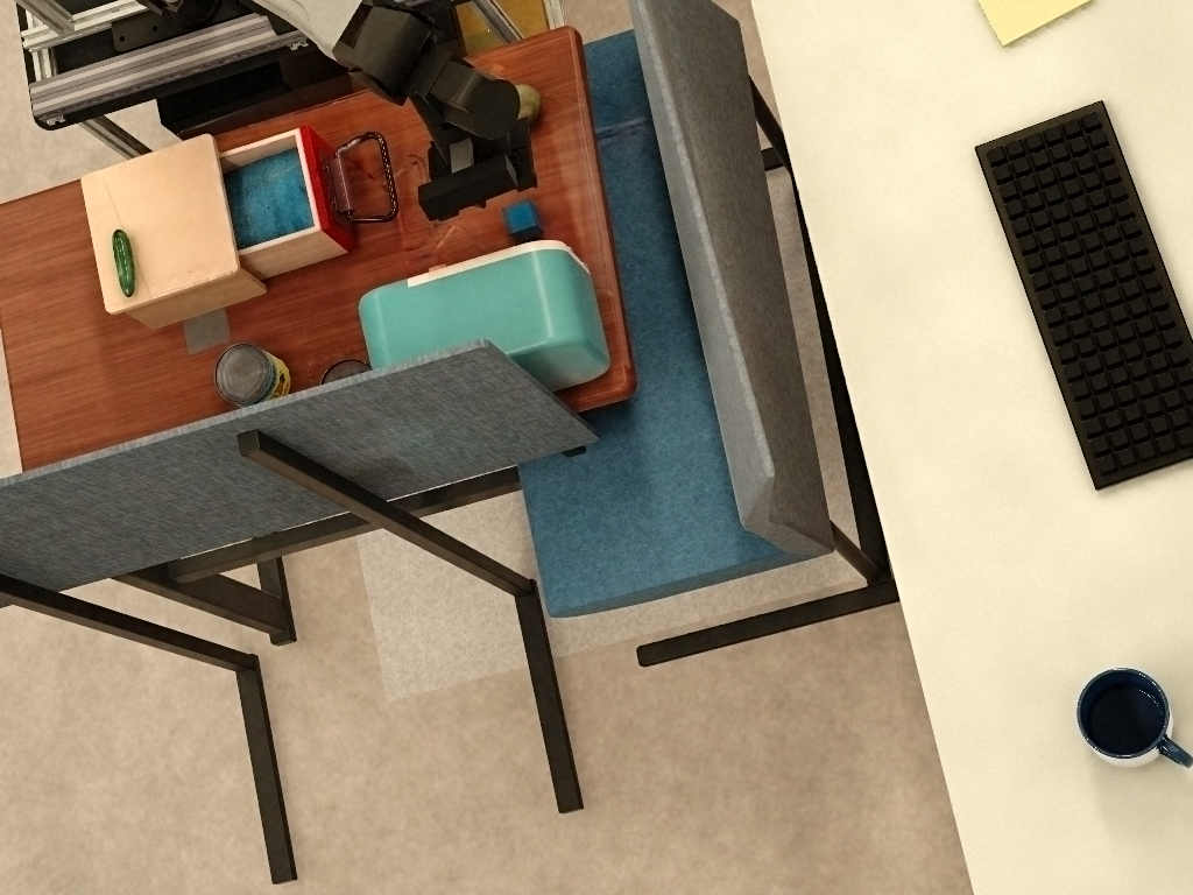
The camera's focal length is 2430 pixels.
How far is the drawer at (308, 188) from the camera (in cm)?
257.5
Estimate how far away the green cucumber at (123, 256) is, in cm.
257.1
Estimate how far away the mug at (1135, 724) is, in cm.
207.5
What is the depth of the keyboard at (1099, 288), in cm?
237.1
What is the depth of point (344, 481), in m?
2.50
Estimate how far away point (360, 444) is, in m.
2.41
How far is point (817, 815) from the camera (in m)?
3.00
